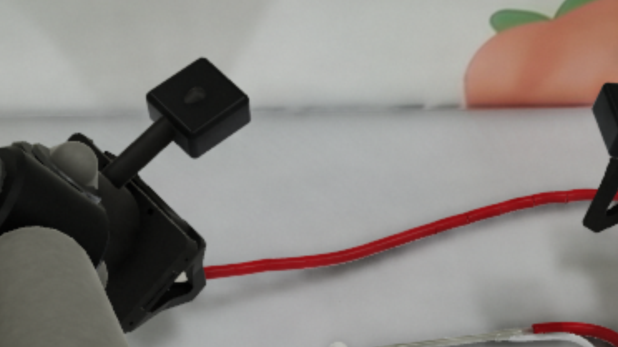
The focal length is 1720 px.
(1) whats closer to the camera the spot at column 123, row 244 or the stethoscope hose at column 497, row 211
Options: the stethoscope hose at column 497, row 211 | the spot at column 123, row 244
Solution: the spot at column 123, row 244
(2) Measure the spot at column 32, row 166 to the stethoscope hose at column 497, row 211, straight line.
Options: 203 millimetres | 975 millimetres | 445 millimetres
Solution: 445 millimetres
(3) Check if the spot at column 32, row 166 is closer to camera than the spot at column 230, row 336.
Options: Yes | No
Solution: Yes
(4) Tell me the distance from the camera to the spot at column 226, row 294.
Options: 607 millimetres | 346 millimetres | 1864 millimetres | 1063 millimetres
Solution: 1063 millimetres
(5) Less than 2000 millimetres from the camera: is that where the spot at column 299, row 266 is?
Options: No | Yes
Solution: Yes
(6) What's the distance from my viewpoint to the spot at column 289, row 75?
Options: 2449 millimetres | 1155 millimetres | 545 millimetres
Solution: 1155 millimetres
